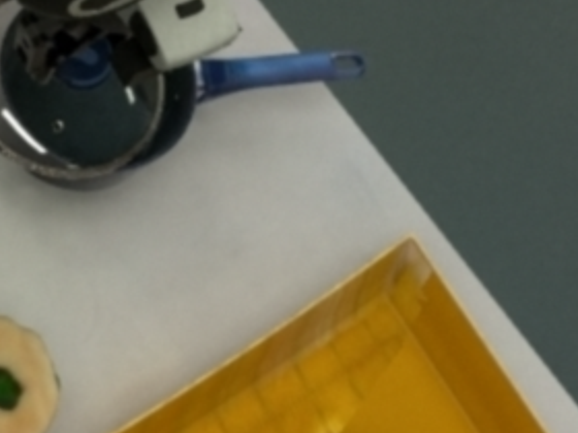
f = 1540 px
Please tell me the depth of the green vegetable at pixel <1, 384> as seen from the camera. Measure in m. Just the number.
Answer: 1.21
Please tell me the depth of the spot at pixel <190, 306> as seen from the camera. Measure in m. Just the number.
Answer: 1.35
Please tell me the depth of the spot at pixel <548, 332> as seen from the camera. Measure in m. Just the number.
Answer: 2.37
Please tell me the depth of the spot at pixel <325, 343> as seen from the camera. Measure in m. Just the number.
Answer: 1.39
Please tell me the depth of the spot at pixel <19, 417> as seen from the camera. Measure in m. Just the number.
Answer: 1.19
Please tell me the depth of the spot at pixel <465, 120> as seen from the camera. Measure in m. Just the number.
Answer: 2.44
The spot at pixel <426, 184> or the spot at pixel <434, 361>, which one's closer?
Answer: spot at pixel <434, 361>
